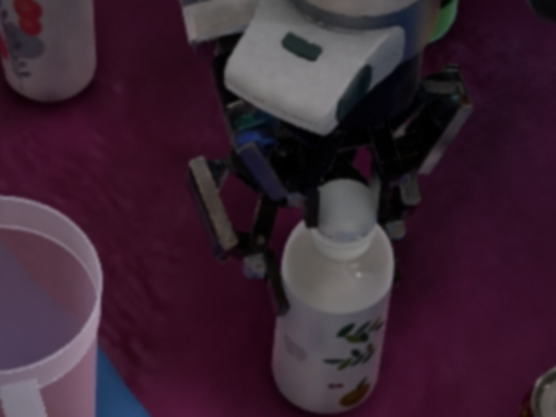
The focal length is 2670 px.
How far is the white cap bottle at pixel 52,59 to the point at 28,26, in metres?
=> 0.04 meters
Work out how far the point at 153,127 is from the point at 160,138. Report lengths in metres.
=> 0.01 meters
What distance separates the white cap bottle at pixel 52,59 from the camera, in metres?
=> 1.81 meters
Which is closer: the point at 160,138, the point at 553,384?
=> the point at 553,384
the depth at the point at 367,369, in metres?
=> 1.67 meters
